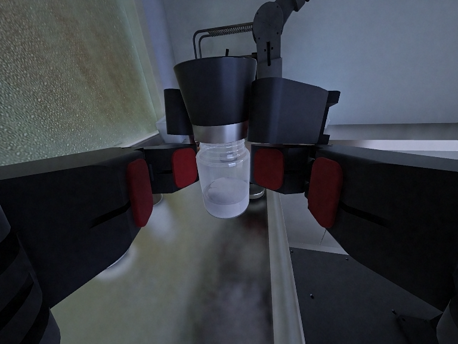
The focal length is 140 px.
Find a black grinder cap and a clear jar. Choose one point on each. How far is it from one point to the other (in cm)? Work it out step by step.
Black grinder cap: pixel (207, 109), depth ~ 9.8 cm
Clear jar: pixel (223, 164), depth ~ 11.9 cm
Offset across the image ~ 3.8 cm
Depth offset = 11.9 - 9.8 = 2.1 cm
Distance = sqrt(offset across the image**2 + depth offset**2) = sqrt(3.8**2 + 2.1**2) = 4.3 cm
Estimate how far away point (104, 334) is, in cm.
14.1
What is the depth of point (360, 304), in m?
0.437
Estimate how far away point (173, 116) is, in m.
0.128
